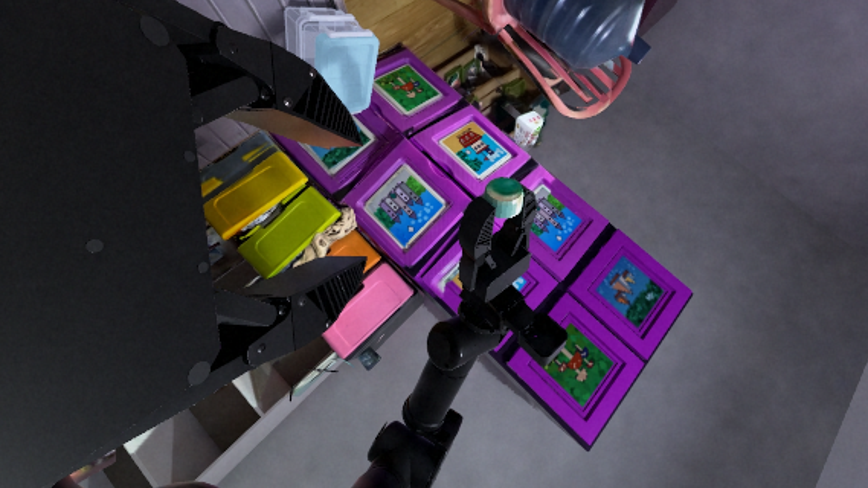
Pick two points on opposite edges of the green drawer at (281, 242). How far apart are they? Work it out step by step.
Real size ≈ 31.4 cm
Edges: (253, 267), (329, 202)
Apparent size = sqrt((329 - 253)^2 + (267 - 202)^2) = 100 px
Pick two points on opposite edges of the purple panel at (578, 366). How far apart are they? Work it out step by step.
Real size ≈ 32.3 cm
Edges: (546, 402), (610, 332)
Apparent size = sqrt((610 - 546)^2 + (402 - 332)^2) = 95 px
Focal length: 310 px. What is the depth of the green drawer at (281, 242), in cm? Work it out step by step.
Depth = focal length * real size / apparent size = 310 * 31.4 / 100 = 97.3 cm
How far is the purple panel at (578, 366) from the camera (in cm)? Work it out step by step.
Depth = focal length * real size / apparent size = 310 * 32.3 / 95 = 105.4 cm
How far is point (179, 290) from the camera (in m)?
0.06
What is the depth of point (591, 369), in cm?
103.7
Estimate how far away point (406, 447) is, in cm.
54.2
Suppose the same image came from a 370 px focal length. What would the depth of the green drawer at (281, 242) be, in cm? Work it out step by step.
Depth = focal length * real size / apparent size = 370 * 31.4 / 100 = 116.2 cm
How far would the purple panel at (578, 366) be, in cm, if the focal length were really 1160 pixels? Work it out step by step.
Depth = focal length * real size / apparent size = 1160 * 32.3 / 95 = 394.4 cm
